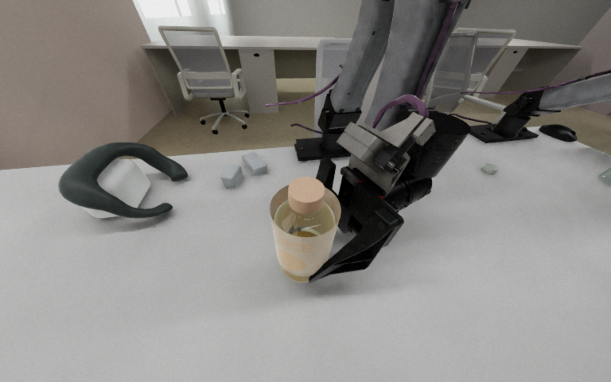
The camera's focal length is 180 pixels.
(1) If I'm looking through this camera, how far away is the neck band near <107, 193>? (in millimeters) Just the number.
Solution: 283
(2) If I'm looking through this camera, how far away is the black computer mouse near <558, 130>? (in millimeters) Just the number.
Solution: 617
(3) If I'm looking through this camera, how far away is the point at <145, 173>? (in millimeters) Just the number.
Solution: 444
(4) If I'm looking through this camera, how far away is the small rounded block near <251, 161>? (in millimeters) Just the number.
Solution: 448
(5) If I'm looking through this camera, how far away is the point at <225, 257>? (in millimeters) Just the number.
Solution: 300
